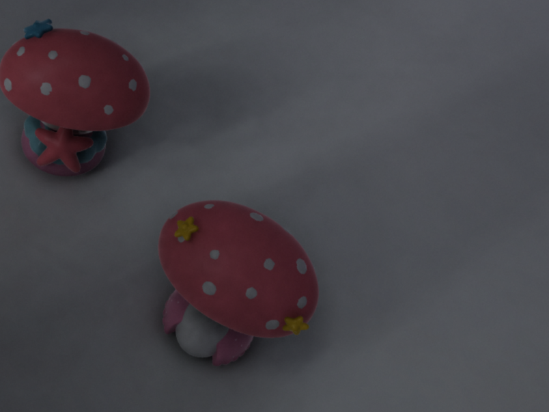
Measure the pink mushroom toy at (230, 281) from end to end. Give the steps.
Actual size ≈ 4.4 cm
Edges: (173, 285), (316, 276)
Size in pixels = sqrt((316 - 173)^2 + (285 - 276)^2) = 143 px
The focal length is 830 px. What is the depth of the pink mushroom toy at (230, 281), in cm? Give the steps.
Depth = focal length * actual size / size in pixels = 830 * 4.4 / 143 = 25.5 cm
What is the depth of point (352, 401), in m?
0.286
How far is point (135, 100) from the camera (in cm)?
29.4
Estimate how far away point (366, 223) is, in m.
0.340
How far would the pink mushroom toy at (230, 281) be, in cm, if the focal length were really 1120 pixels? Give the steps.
Depth = focal length * actual size / size in pixels = 1120 * 4.4 / 143 = 34.5 cm
